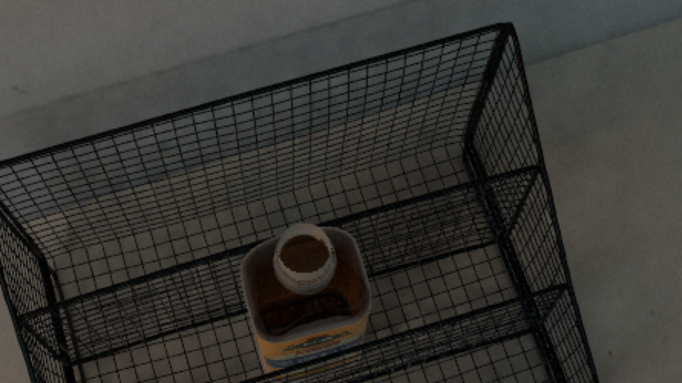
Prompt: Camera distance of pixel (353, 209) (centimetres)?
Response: 95.7 cm

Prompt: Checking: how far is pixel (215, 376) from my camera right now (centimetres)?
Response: 91.1 cm

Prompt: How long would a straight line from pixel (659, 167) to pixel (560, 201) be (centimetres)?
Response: 9.1 cm

